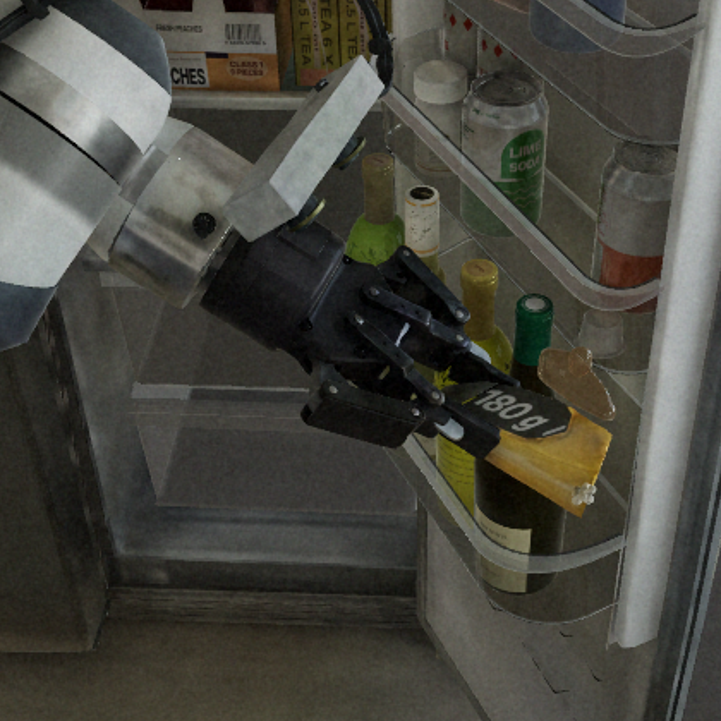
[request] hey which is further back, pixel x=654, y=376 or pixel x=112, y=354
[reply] pixel x=112, y=354
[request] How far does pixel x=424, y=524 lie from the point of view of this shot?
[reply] 1.57 meters
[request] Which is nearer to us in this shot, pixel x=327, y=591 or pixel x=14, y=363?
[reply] pixel x=14, y=363
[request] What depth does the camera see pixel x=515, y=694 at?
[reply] 1.45 meters
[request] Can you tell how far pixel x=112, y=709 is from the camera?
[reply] 1.76 meters
